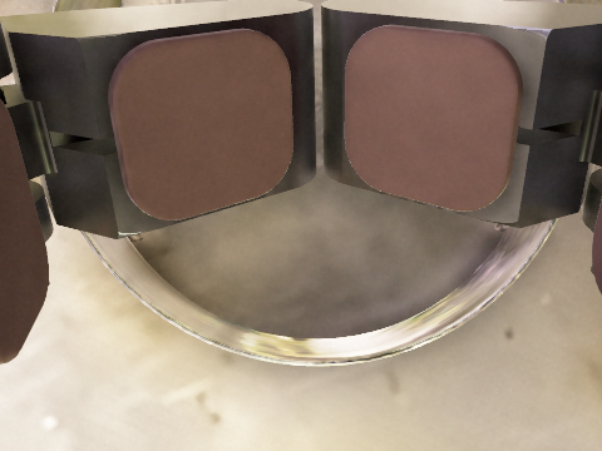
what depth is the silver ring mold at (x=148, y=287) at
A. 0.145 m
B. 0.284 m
A.
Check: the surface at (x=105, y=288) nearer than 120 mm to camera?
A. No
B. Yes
A.
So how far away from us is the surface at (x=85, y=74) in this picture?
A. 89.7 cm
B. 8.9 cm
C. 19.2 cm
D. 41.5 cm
B.
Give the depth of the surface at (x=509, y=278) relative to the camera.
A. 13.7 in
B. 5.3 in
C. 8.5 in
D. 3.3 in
B.
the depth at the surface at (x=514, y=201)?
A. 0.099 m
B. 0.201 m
A.
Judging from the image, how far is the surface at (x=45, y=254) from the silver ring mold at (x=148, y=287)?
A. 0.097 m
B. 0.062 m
B.
